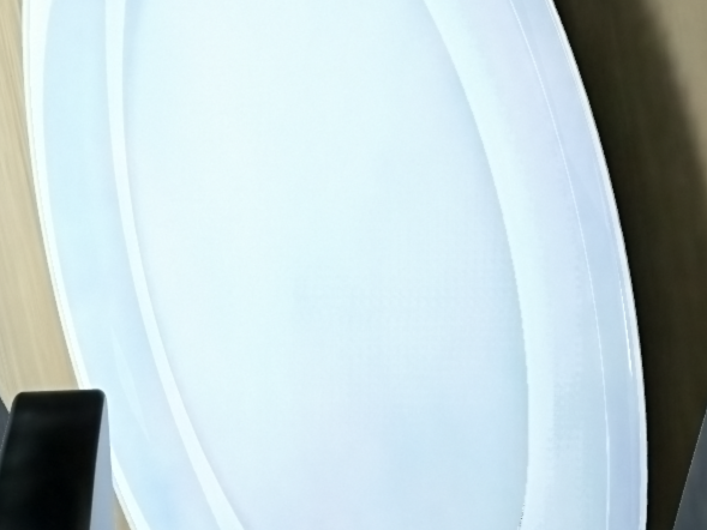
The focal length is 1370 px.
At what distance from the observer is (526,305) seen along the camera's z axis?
0.162 m

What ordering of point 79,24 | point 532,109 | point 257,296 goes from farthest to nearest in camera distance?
point 79,24, point 257,296, point 532,109

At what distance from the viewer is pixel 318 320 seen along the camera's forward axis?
0.729ft

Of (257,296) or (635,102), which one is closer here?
(635,102)

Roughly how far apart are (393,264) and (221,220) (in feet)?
0.181

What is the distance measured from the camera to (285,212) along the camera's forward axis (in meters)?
0.224

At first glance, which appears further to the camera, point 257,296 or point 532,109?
point 257,296

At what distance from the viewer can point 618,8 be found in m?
0.152

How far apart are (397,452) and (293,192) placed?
1.76 inches

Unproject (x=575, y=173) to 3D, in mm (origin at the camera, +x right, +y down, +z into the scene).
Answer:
(23, -9, 144)

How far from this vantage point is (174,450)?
0.280 meters

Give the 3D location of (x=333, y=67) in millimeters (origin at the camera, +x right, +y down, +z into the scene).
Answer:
(-3, -29, 202)

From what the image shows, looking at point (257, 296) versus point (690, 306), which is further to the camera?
point (257, 296)

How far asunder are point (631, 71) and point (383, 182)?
0.172ft

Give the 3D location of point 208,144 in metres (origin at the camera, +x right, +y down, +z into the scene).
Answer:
(-0.026, -0.022, 0.244)

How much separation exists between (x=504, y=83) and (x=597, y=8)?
1.3 cm

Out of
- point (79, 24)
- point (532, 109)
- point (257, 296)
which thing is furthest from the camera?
point (79, 24)

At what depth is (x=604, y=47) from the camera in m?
0.155

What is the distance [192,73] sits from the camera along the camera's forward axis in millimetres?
243

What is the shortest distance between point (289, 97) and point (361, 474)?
61 mm

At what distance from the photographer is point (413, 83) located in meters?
0.186

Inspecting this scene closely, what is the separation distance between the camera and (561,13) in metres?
0.160
